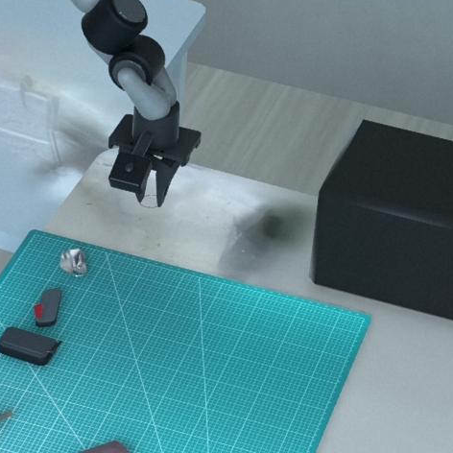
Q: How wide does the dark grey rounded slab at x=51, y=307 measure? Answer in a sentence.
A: My estimate is 0.03 metres.
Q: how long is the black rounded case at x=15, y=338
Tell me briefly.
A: Approximately 0.07 metres.
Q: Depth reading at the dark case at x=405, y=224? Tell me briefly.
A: 2.58 metres from the camera.
